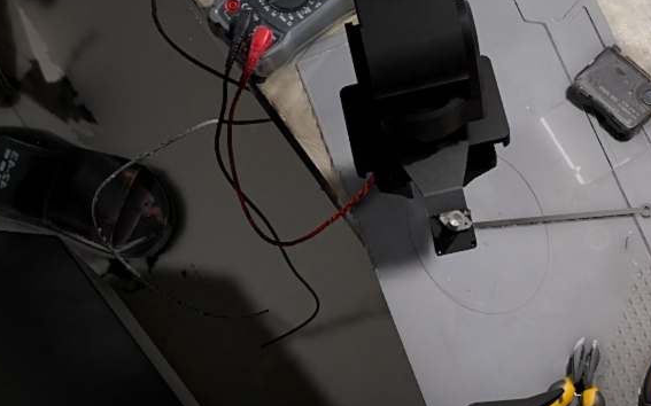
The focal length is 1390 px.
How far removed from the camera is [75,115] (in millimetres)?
1675

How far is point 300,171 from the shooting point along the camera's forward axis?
5.320ft

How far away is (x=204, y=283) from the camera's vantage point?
62.70 inches

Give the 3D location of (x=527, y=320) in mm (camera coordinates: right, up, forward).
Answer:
(143, -83, 982)

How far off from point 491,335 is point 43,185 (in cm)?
78.9

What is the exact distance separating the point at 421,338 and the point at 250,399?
0.592 m

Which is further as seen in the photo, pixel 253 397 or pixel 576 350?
pixel 253 397

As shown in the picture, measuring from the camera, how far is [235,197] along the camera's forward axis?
5.316 feet

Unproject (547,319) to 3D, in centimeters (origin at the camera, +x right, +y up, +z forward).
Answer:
(15.7, -8.2, 98.1)

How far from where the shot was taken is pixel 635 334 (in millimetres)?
971

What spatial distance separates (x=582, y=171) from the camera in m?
1.011

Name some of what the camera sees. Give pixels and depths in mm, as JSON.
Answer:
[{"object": "black clock movement", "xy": [629, 100], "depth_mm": 1007}]

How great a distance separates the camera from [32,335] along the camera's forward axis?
1.343 metres

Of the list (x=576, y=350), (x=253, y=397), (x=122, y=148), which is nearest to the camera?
(x=576, y=350)

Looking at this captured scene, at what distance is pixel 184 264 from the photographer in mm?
1602

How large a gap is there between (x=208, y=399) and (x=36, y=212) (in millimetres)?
299

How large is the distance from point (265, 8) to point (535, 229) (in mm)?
259
